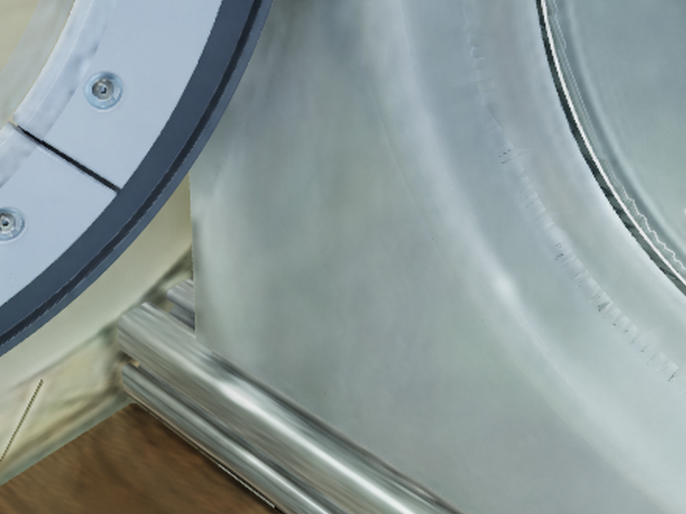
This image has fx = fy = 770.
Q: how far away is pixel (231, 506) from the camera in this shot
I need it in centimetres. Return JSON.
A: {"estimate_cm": 25.6}
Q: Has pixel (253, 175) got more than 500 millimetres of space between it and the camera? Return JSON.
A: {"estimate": false}
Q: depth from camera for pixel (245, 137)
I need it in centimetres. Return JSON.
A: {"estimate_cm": 20.6}
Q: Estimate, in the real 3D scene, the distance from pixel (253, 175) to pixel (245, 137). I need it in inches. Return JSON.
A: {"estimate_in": 0.4}
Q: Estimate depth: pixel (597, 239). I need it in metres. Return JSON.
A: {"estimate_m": 0.186}
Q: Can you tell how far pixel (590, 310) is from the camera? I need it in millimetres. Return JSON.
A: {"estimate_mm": 188}
